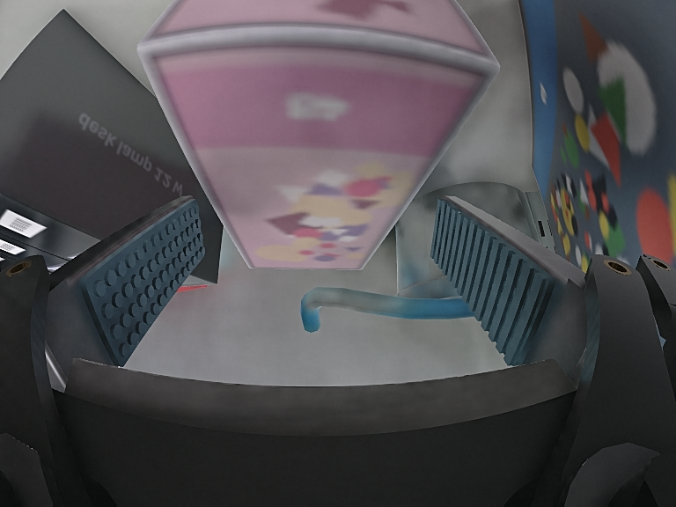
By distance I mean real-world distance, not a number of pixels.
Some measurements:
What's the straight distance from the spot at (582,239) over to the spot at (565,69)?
approx 9.1cm
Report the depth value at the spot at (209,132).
Roughly 6.8cm.
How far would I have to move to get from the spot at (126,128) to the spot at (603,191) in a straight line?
Straight line: 23.4cm.
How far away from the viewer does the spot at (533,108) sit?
It's roughly 15.3cm from the lens.
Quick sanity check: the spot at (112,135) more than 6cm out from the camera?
yes
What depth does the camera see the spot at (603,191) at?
Maybe 8.4cm.
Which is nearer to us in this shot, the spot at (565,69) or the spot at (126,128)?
Should be the spot at (565,69).
